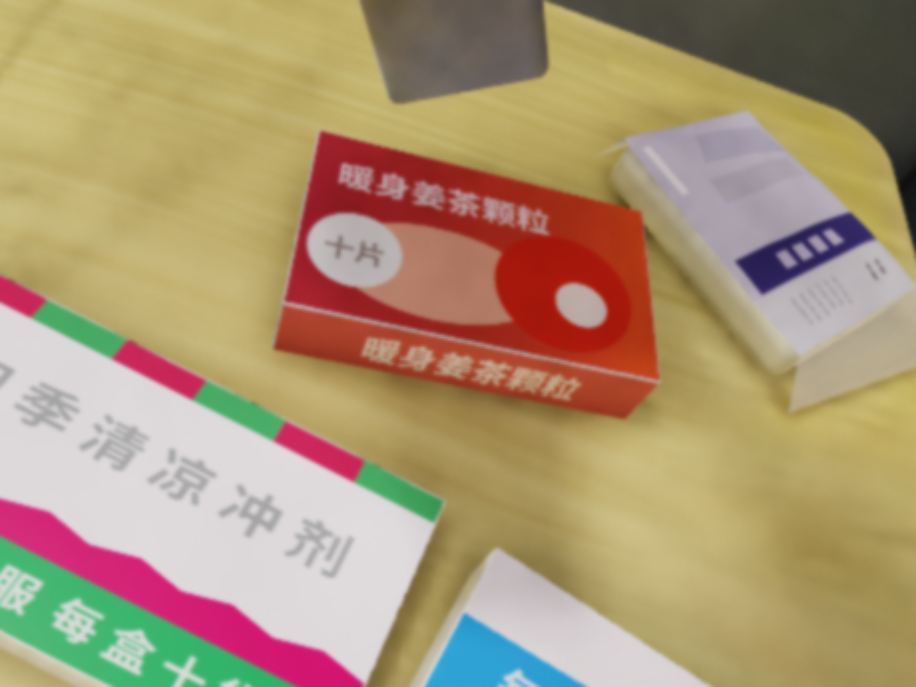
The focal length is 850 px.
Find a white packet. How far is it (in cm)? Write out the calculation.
Pixel: (686, 194)
Opposite edges: (680, 125), (879, 380)
Span in the image = sqrt((879 - 680)^2 + (380 - 125)^2) = 323 px
True span ≈ 11.4 cm
Depth = focal length * true span / span in the image = 850 * 11.4 / 323 = 30.0 cm
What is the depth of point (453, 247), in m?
0.246
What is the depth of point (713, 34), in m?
0.395
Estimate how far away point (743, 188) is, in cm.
30.2
